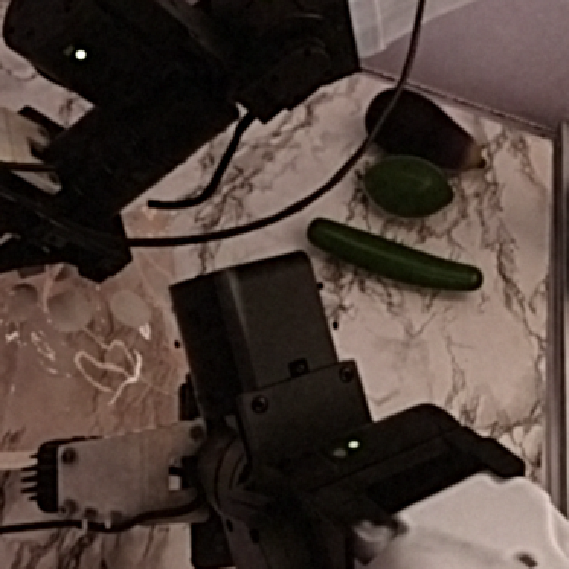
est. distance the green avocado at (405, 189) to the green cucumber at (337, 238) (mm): 90
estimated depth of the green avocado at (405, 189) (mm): 725
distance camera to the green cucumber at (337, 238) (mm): 690
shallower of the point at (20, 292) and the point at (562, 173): point at (20, 292)
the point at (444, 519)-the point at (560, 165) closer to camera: point at (444, 519)
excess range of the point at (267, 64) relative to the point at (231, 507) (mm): 131
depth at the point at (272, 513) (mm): 252
